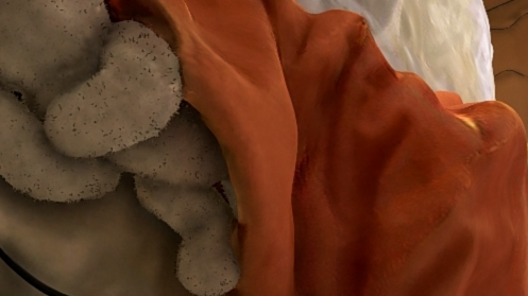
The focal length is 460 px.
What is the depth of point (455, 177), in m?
0.285
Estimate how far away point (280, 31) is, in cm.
32.3
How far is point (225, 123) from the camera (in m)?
0.208
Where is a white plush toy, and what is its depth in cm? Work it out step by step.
Pixel: (45, 47)
Opposite edges: (29, 196), (166, 42)
Size in pixels = √((166 - 29)² + (196 - 42)²) = 206 px
Physical size ≈ 8.7 cm
Depth = focal length · physical size / size in pixels = 460 · 8.7 / 206 = 19.4 cm
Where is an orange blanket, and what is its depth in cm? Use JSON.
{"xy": [370, 185], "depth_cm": 31.6}
